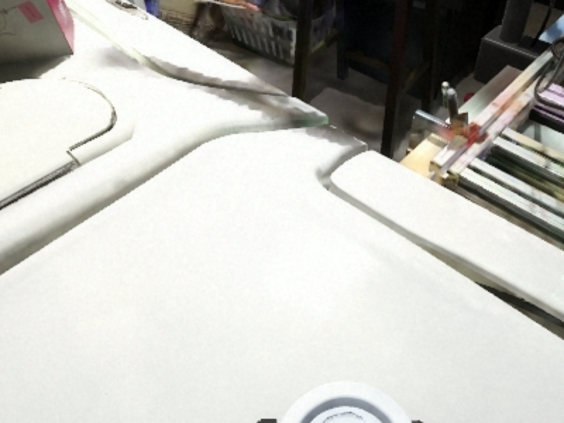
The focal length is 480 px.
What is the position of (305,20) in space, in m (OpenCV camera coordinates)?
(0.083, -0.618, 1.502)

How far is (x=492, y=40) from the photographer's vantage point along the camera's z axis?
0.702 meters

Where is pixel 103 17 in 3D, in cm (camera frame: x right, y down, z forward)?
(-20.1, -22.5, 56.3)

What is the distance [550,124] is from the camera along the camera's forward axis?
0.598 meters

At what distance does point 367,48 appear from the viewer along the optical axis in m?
1.819

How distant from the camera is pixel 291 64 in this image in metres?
2.008

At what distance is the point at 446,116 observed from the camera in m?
1.754

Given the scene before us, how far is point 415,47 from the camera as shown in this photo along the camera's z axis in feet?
5.405

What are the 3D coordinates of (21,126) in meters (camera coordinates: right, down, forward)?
(-0.191, -0.066, 0.381)

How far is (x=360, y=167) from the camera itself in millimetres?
408

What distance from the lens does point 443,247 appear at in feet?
1.046

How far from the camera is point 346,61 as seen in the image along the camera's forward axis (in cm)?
187.5

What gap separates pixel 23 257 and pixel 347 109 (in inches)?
63.23
